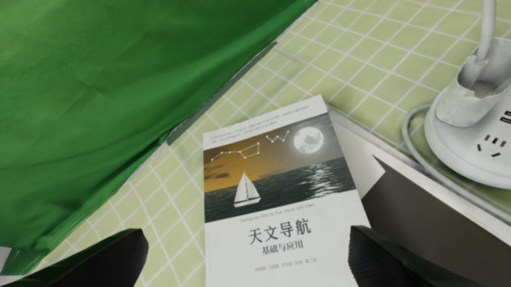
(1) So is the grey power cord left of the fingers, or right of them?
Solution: right
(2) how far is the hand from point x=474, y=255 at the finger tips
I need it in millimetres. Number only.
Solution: 241
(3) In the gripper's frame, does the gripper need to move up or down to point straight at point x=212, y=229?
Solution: down
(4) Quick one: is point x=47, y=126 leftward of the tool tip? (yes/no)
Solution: yes
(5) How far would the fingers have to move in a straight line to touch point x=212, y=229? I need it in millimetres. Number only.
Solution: 186
